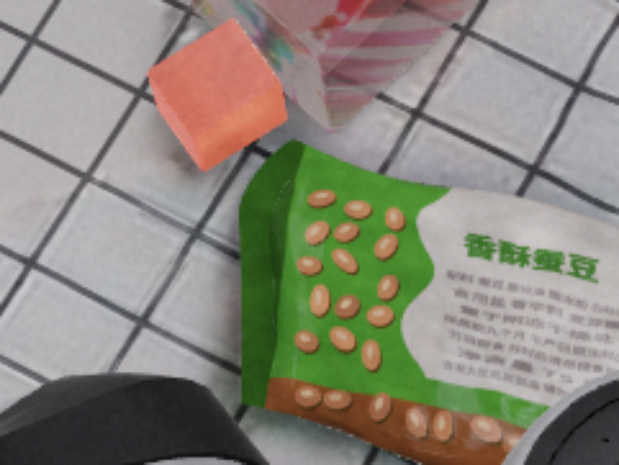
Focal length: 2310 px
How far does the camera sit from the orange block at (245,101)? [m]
Approx. 0.817 metres
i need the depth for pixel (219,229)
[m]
Approx. 0.835 metres
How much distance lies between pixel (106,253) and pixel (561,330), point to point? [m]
Approx. 0.168 metres
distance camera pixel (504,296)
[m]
Approx. 0.791 metres
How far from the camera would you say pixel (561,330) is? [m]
Approx. 0.787 metres
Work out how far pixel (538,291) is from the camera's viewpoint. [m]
Approx. 0.792 metres
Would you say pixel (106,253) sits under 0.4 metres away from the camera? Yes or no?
No
